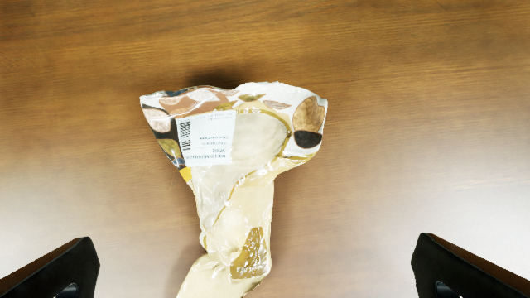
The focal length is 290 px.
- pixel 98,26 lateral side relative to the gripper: left
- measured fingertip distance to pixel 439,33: 10.3 inches
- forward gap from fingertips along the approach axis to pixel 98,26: 7.9 inches
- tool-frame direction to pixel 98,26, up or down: up
